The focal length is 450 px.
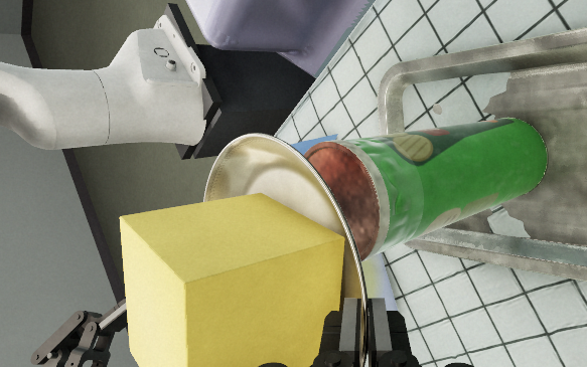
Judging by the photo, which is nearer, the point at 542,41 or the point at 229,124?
the point at 542,41

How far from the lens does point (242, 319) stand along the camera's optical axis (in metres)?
0.171

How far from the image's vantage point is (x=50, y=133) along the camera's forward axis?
0.658 metres

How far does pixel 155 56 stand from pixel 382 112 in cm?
44.8

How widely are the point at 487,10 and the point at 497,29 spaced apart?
0.061 feet

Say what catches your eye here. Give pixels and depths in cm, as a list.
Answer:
- green can [497,156]: 28.8 cm

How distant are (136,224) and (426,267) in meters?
0.333

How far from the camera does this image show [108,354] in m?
0.443

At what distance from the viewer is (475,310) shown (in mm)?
414

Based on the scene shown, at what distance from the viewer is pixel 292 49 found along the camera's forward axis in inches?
29.65

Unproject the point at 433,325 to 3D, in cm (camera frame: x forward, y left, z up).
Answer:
(46.0, -14.9, -15.0)

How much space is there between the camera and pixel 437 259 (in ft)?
1.446

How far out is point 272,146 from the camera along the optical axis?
215 millimetres

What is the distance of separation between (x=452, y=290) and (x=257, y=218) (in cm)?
29.8

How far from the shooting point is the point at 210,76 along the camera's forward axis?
0.750 metres

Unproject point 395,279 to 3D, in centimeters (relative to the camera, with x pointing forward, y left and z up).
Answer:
(49.2, -11.5, -10.7)
